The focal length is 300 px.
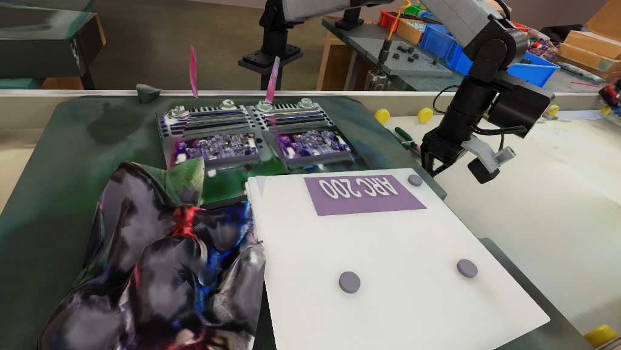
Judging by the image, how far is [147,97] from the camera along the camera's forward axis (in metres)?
0.527

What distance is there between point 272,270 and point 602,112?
1466mm

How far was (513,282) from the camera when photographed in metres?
0.299

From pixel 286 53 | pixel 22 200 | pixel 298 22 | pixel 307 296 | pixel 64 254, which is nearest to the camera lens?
pixel 307 296

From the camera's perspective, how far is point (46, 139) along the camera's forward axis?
419 millimetres

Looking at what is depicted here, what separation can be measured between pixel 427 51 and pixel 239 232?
1.142 m

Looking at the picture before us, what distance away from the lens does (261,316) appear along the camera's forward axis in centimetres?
28.4

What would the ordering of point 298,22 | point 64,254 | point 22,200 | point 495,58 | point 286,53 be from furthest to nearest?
point 286,53 > point 298,22 > point 495,58 > point 22,200 > point 64,254

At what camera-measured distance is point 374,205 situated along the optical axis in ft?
1.148

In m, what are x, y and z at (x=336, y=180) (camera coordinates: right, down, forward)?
(0.032, 0.006, 0.373)

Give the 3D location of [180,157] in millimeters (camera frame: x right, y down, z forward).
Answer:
(-173, -24, 396)

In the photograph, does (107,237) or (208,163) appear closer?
(107,237)

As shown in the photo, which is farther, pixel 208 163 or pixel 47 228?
pixel 208 163

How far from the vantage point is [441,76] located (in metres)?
0.950

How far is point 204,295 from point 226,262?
1.94 inches

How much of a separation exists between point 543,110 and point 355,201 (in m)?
0.317

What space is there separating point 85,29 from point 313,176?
0.588m

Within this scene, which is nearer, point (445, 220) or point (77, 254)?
point (77, 254)

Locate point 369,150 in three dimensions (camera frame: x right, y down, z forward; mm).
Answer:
(107, -43, 540)

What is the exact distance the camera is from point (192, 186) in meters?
0.350

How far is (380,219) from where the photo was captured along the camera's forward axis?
0.336 metres

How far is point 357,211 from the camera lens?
0.336 m

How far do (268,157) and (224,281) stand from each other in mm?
217
